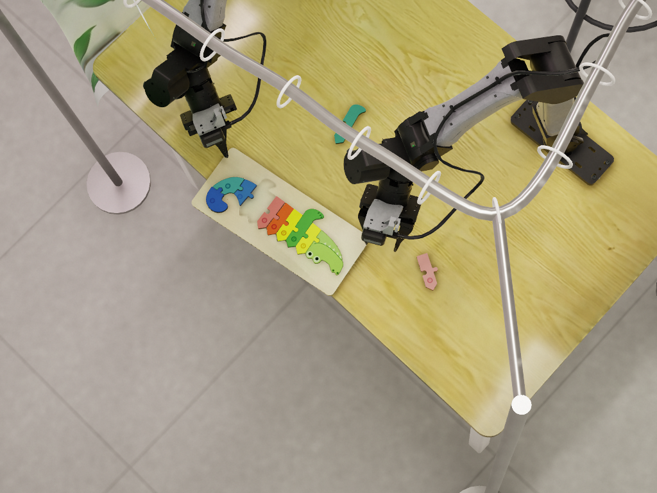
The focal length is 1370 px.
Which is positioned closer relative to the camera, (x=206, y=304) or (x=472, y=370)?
(x=472, y=370)

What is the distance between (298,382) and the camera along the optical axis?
3.219 meters

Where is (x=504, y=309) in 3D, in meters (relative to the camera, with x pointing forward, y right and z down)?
(1.531, 0.197, 0.070)

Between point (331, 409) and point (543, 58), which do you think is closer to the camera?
point (543, 58)

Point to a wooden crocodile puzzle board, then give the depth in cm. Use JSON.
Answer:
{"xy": [271, 189], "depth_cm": 256.7}

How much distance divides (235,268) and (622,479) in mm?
1033

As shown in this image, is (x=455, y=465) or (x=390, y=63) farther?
(x=455, y=465)

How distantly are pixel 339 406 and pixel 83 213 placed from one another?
31.48 inches

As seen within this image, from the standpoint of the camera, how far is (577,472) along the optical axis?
3.112m

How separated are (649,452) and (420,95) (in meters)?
1.069

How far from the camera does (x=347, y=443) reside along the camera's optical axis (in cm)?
317.1

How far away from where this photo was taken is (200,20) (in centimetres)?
237.0

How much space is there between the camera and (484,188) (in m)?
2.540

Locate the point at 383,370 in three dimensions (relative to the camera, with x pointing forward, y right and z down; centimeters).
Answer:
(321.1, 12.9, 29.2)

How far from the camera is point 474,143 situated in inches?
101.00

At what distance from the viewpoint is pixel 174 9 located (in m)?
1.662

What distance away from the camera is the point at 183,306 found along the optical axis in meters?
3.292

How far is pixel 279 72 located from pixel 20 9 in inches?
46.43
